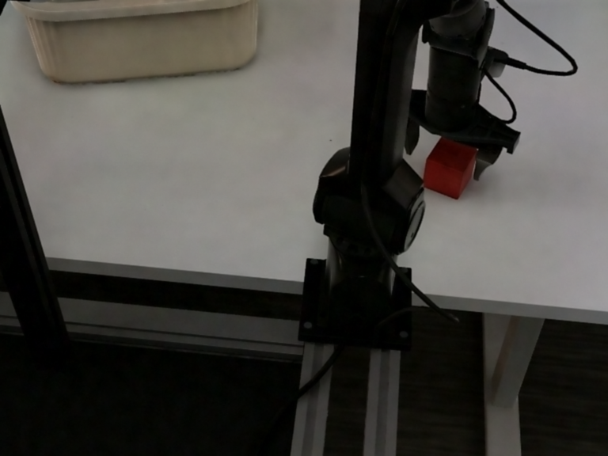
* **estimated depth of the spot at pixel (x=544, y=105):** 129 centimetres
* **the spot at pixel (x=222, y=197) distance from viewpoint:** 116 centimetres
* **the spot at pixel (x=24, y=67) camera depth:** 132 centimetres
* **farthest of the spot at pixel (x=252, y=419) and the spot at pixel (x=513, y=279):** The spot at pixel (x=513, y=279)
* **straight-line distance the spot at pixel (x=544, y=105) to the spot at pixel (x=252, y=419):** 65 centimetres
